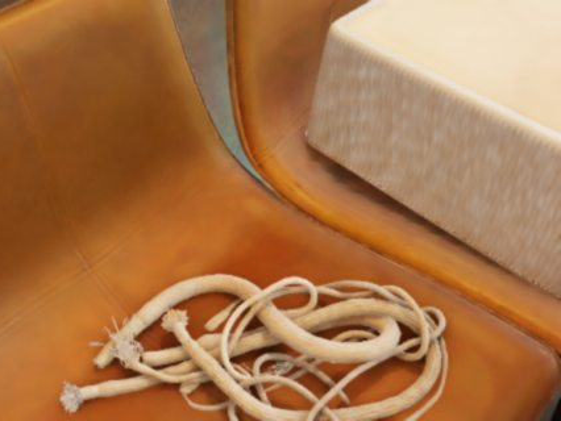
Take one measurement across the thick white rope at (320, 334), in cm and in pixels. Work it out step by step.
True size ≈ 13.0 cm
Opposite edges: (260, 327), (397, 343)
Apparent size = √((397 - 260)² + (343 - 327)²) = 138 px
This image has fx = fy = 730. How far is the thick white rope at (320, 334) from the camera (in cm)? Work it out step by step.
Distance from the camera = focal length · true size / apparent size = 730 · 13.0 / 138 = 68.8 cm
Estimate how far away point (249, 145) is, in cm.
81.4
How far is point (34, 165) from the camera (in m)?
0.661
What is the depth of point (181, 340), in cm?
69.3
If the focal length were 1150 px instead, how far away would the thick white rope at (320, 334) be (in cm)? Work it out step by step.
Distance from the camera = focal length · true size / apparent size = 1150 · 13.0 / 138 = 108.3 cm
